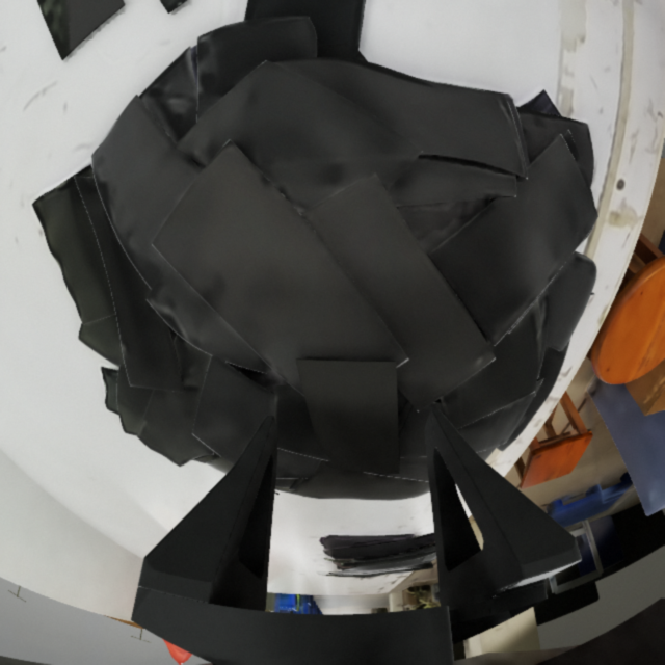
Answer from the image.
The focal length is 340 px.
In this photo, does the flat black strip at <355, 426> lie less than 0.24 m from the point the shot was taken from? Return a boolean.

true

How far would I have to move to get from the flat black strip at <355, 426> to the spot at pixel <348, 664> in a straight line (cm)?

approx 12.1 cm

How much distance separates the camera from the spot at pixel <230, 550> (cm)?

Around 6.8 cm.

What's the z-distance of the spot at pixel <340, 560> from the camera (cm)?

The depth is 56.4 cm.

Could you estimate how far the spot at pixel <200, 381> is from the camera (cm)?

The camera is 19.9 cm from the spot at pixel <200, 381>.

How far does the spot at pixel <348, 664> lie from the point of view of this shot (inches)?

Roughly 1.7 in from the viewpoint.

